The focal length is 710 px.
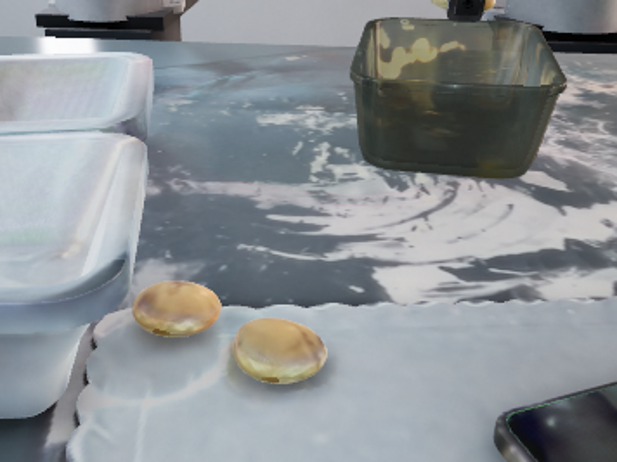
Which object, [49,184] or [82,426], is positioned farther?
[49,184]

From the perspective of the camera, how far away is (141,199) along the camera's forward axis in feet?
1.045

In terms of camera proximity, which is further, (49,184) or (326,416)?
(49,184)

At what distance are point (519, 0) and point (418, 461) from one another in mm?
685

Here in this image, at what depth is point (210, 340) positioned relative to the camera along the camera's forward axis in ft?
1.071

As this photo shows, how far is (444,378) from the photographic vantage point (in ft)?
1.026

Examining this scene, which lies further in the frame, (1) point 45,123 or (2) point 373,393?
(1) point 45,123

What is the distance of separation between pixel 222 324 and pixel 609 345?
17.2 cm

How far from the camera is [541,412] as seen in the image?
283mm

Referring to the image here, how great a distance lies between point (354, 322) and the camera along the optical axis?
13.51 inches

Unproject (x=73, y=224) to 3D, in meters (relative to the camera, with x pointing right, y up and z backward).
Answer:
(-0.123, 0.003, -0.362)

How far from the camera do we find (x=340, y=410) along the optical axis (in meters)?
0.292

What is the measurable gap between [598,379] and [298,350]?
12.5 cm

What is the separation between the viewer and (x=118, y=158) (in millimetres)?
357

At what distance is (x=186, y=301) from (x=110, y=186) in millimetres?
77

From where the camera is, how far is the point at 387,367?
0.316 m

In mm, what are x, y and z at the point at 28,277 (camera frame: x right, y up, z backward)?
(-137, -23, -337)
